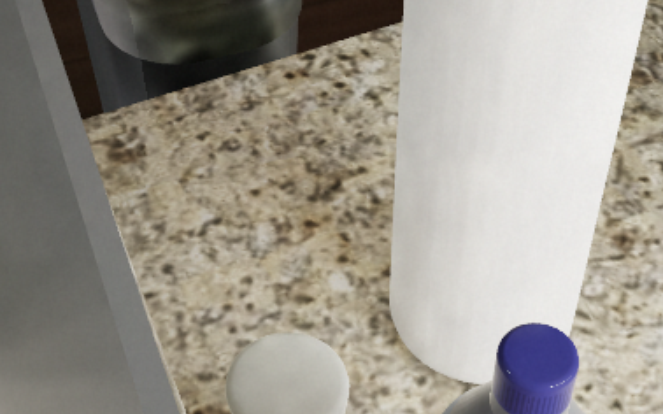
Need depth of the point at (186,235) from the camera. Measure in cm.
62.7 cm

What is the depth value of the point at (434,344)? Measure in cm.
55.3 cm

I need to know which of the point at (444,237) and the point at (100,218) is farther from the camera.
The point at (444,237)

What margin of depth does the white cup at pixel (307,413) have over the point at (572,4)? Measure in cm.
8.9 cm

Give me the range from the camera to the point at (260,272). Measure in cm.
61.2 cm

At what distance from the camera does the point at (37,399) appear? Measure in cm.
26.6 cm

